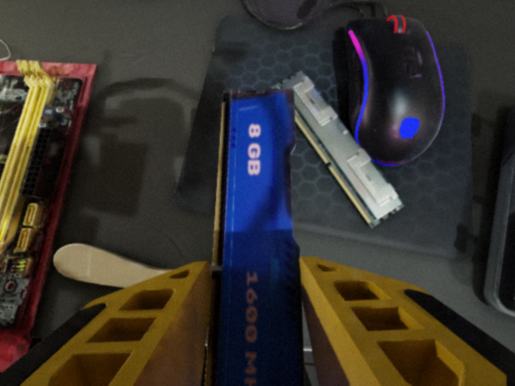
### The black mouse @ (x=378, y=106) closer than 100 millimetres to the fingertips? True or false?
false

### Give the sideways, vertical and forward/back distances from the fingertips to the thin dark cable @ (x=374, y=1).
112 millimetres to the right, 124 millimetres up and 197 millimetres forward

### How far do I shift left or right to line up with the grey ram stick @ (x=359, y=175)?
80 millimetres to the right

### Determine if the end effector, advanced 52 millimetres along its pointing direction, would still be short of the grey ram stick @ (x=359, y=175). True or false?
true

